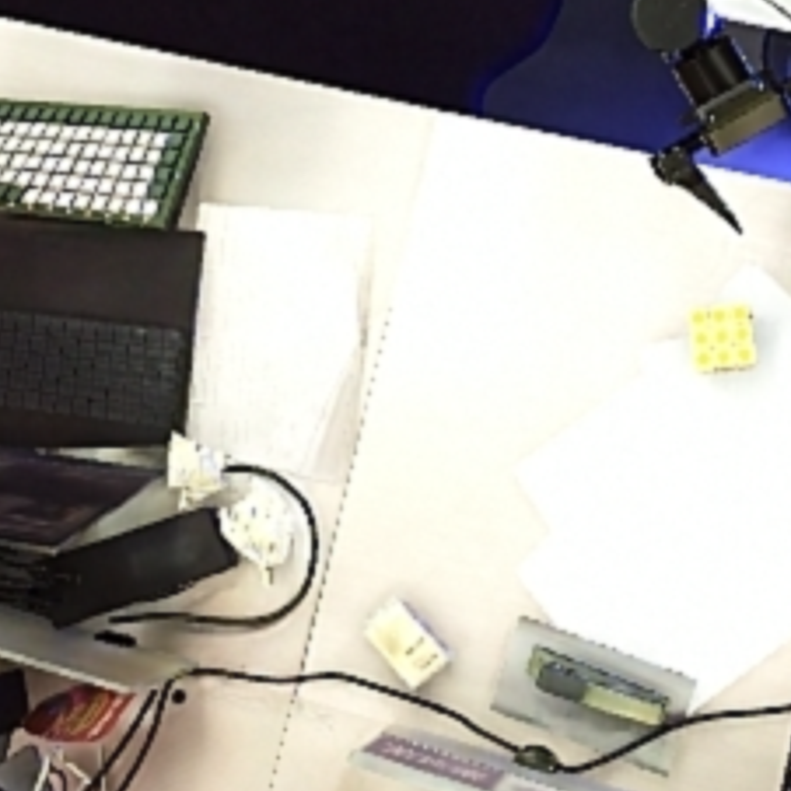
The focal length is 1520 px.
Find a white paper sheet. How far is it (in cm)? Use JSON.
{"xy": [537, 572], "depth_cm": 145.4}
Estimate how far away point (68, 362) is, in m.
1.549
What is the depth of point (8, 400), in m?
1.554
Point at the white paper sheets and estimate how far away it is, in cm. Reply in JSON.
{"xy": [239, 411], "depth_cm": 153.1}
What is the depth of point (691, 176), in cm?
127.9
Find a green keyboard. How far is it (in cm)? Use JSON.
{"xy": [117, 159], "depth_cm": 156.2}
